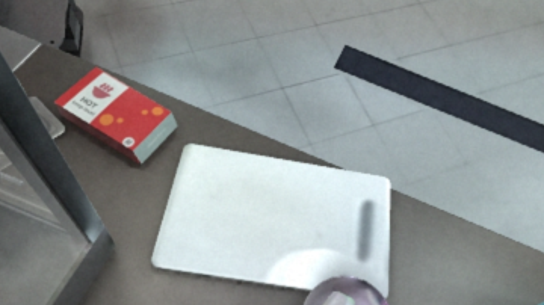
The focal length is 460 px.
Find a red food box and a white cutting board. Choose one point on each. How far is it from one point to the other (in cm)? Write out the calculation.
Red food box: at (118, 124), depth ≈ 84.1 cm
White cutting board: at (251, 240), depth ≈ 82.5 cm
Gap in the image plane ≈ 32.0 cm
Depth gap = 84.1 - 82.5 = 1.6 cm
Distance = √(gap in the image plane² + depth gap²) = √(32.0² + 1.6²) = 32.0 cm
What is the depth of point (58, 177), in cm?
53.0
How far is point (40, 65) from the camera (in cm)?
94.4
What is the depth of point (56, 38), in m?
1.443
